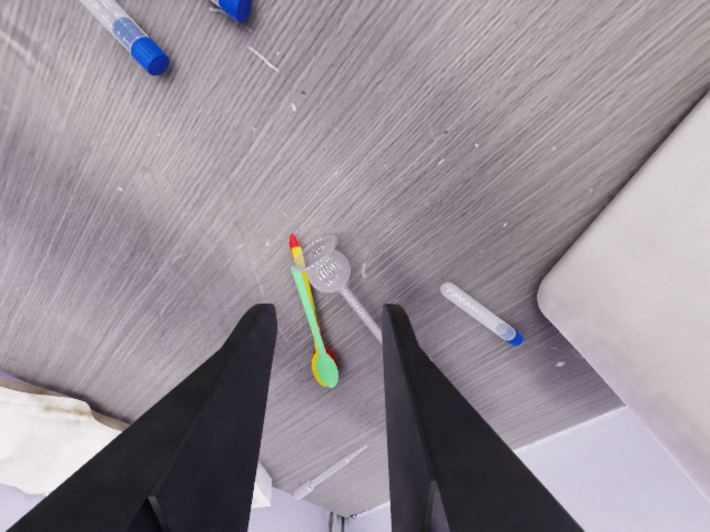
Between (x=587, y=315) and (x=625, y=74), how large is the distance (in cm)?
13.1

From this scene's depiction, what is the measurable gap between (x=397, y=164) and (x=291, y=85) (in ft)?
0.238

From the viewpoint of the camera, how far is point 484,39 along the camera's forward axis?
0.422 ft

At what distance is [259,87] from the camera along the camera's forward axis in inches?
5.45

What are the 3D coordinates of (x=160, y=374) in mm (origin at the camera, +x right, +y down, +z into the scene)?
(-189, 105, 248)

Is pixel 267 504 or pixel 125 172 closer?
pixel 125 172

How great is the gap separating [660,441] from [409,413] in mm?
142

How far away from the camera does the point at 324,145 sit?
0.152 m

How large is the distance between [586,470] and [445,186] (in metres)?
0.371

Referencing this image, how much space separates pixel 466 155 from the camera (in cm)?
15.4

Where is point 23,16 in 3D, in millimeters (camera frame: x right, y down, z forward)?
(-162, -123, 125)

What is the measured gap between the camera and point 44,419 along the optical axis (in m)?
0.244

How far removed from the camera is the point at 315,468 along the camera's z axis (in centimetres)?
33.2

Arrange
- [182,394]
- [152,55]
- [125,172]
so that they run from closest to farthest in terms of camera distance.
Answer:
[182,394] → [152,55] → [125,172]

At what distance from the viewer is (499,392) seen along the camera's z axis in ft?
0.850

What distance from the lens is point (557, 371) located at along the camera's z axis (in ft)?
0.801

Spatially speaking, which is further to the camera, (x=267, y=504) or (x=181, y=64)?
(x=267, y=504)
